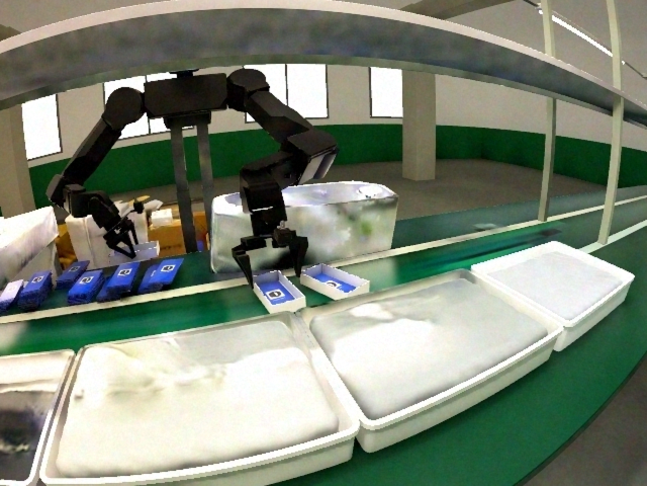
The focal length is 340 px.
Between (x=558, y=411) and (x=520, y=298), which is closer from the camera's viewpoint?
(x=558, y=411)

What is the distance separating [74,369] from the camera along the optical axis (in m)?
0.364

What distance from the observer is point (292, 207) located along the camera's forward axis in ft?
2.574

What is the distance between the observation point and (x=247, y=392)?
1.135ft

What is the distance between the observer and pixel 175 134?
1.038 metres

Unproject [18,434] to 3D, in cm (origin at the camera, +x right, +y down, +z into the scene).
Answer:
(-41.6, 26.2, 27.0)

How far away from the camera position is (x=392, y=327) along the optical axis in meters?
0.475

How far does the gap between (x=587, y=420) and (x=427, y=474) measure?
243 millimetres

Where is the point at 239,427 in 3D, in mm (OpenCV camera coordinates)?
(-85, 185, 297)

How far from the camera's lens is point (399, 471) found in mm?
305

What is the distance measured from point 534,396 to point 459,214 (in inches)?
37.28

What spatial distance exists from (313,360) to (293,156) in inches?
19.63

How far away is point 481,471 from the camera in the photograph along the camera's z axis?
286 mm

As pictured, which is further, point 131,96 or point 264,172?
point 131,96

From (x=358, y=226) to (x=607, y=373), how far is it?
0.658 metres

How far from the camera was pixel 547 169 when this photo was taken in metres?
1.052

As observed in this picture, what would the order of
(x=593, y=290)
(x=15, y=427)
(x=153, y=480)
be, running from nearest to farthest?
(x=153, y=480)
(x=15, y=427)
(x=593, y=290)
